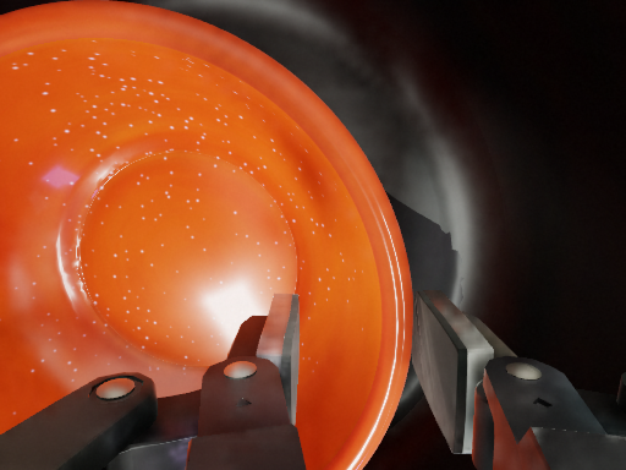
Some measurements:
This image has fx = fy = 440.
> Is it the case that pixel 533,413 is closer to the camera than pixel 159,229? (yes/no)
yes
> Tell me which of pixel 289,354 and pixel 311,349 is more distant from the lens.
pixel 311,349
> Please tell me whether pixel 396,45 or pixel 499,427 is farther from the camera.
pixel 396,45
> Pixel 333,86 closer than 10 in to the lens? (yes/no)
yes
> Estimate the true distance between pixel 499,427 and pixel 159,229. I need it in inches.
~5.6 in
